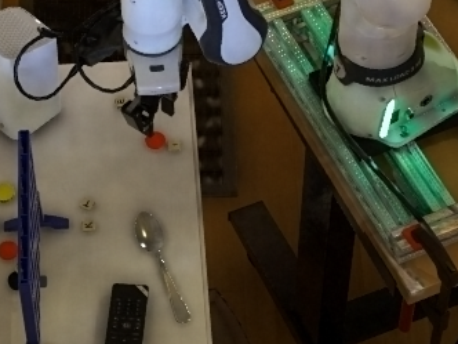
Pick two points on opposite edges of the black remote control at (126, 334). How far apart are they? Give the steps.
Real size ~ 5.4 cm
Endpoints: (106, 332), (143, 336)
Apparent size = sqrt((143 - 106)**2 + (336 - 332)**2) = 37 px
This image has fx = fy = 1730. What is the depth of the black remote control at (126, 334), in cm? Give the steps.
Depth = focal length * real size / apparent size = 1730 * 5.4 / 37 = 252.5 cm
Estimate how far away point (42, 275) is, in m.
2.550
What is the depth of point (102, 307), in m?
2.571
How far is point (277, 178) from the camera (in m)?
3.476
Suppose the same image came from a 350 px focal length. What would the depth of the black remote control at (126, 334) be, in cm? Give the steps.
Depth = focal length * real size / apparent size = 350 * 5.4 / 37 = 51.1 cm
